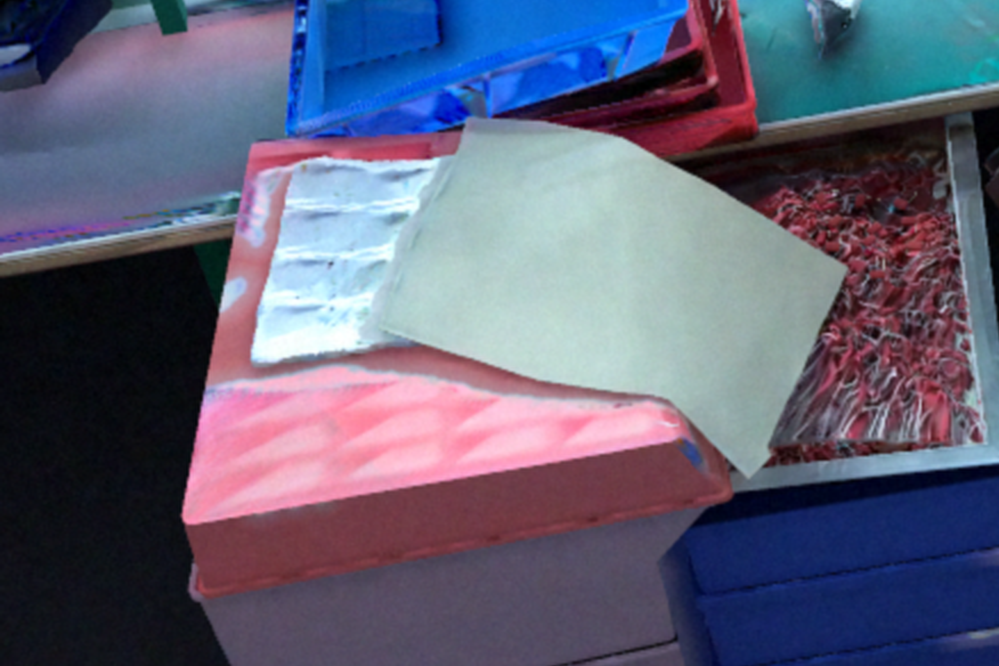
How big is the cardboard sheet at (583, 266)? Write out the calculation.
Real span ≈ 43.8 cm
Edge pixels: (429, 204), (807, 357)
Span in pixels = √((807 - 429)² + (357 - 204)²) = 408 px
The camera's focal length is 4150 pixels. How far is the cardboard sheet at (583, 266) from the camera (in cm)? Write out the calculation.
Depth = focal length × real span / span in pixels = 4150 × 43.8 / 408 = 445.5 cm
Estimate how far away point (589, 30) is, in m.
4.500
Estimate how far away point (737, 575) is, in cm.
461.8
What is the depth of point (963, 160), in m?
4.669
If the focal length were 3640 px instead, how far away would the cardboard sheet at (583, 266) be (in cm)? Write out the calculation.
Depth = focal length × real span / span in pixels = 3640 × 43.8 / 408 = 390.8 cm
